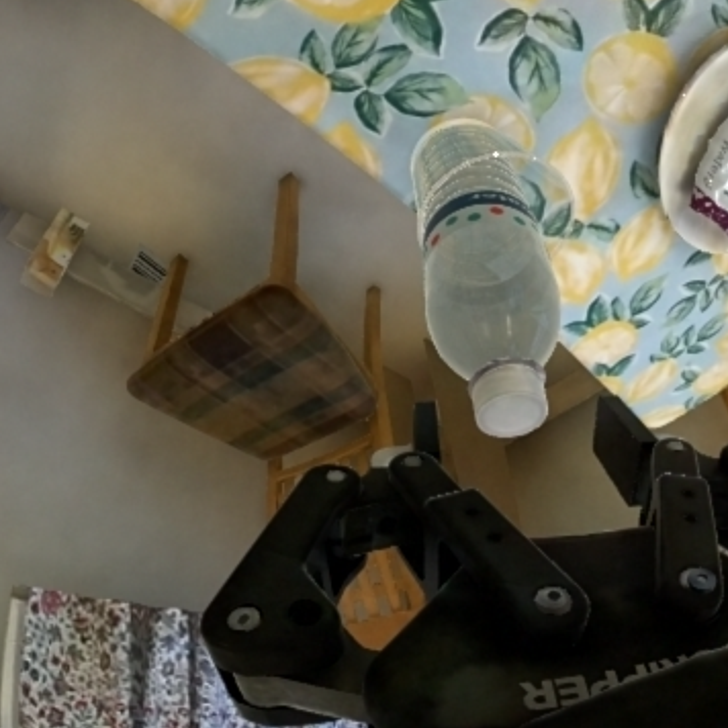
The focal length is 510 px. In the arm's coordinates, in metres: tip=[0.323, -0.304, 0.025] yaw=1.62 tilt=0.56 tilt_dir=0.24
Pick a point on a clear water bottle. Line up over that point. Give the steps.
Clear water bottle: pixel (483, 287)
Spot straight below the gripper: (489, 330)
Gap right in the image ≈ 0.001 m
Gap up in the image ≈ 0.008 m
Image right, in the arm's axes = (cos(yaw), sin(yaw)) = (cos(1.62), sin(1.62)) = (-0.049, 0.999)
Image up, in the arm's axes = (-sin(yaw), cos(yaw)) = (-0.999, -0.049)
Move = gap right × image right + gap up × image up = 0.001 × (-0.049, 0.999) + 0.008 × (-0.999, -0.049) = (-0.008, 0.001) m
New position = tip + move = (0.323, -0.304) + (-0.008, 0.001) = (0.315, -0.303) m
Length of the move = √((-0.008)² + 0.001²) = 0.008 m
Lined up already (within 0.02 m)? 0.008 < 0.02, so yes
